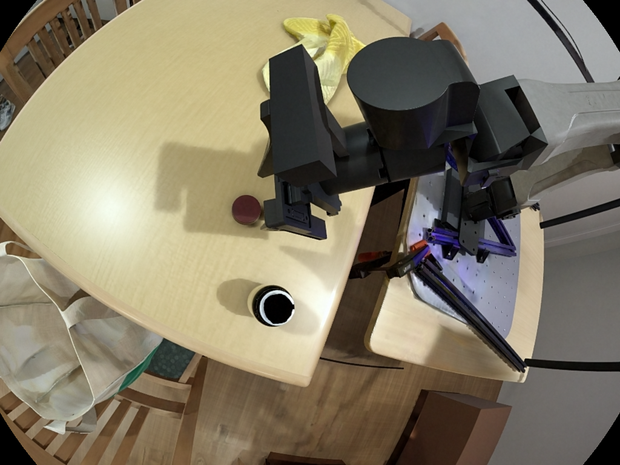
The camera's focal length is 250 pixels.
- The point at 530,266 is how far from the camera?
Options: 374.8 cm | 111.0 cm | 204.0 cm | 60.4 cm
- 60.4 cm
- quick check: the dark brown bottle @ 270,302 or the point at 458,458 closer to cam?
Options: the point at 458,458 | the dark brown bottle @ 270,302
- the dark brown bottle @ 270,302
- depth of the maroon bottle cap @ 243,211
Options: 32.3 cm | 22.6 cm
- 32.3 cm
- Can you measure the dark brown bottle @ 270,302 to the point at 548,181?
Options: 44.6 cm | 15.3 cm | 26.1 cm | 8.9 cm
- 44.6 cm
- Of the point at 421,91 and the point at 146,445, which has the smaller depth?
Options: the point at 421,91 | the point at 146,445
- the point at 421,91
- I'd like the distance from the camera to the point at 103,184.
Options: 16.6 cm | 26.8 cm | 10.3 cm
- 26.8 cm
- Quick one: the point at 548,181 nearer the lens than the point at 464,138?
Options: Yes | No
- No
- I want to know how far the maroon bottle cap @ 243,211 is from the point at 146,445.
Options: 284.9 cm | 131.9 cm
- 131.9 cm
